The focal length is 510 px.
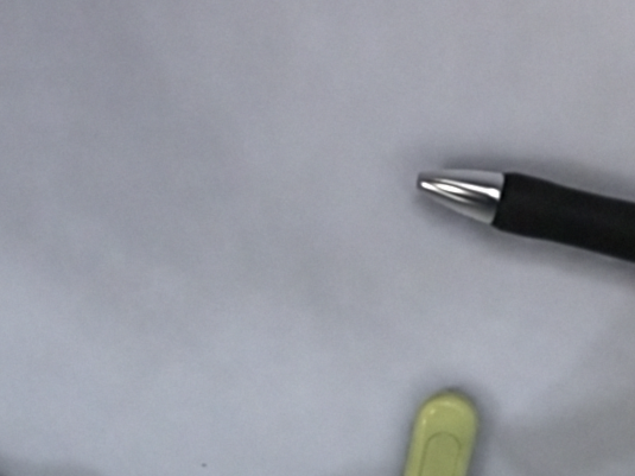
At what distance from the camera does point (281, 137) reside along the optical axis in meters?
0.110

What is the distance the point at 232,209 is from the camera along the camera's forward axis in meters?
0.115

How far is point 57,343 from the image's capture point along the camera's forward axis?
0.434 ft

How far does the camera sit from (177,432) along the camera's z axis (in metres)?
0.131

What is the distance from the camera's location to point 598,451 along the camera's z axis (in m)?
0.106

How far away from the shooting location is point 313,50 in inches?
4.13

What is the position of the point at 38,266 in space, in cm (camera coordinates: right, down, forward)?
(-5.6, 0.9, 12.9)

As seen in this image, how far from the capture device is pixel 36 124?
121mm

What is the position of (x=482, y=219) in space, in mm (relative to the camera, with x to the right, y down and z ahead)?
(33, -3, 94)

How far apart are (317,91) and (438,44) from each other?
0.95 inches

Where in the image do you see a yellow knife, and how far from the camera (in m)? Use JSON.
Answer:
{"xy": [440, 433], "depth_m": 0.107}

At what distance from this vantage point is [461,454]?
0.106 m

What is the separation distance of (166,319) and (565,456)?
0.329 feet

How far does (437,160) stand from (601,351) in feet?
0.184
